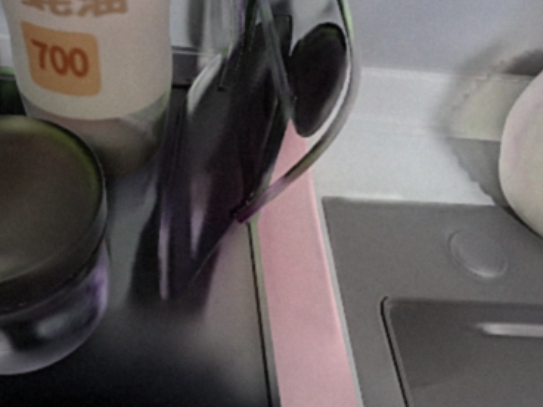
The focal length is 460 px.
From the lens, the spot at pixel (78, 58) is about 18.1 cm away.
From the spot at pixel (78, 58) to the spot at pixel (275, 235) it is 14.8 cm.
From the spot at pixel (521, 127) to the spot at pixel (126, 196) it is 23.3 cm.
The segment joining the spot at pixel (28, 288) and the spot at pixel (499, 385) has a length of 36.9 cm.
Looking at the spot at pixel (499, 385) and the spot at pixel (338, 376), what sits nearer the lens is the spot at pixel (338, 376).
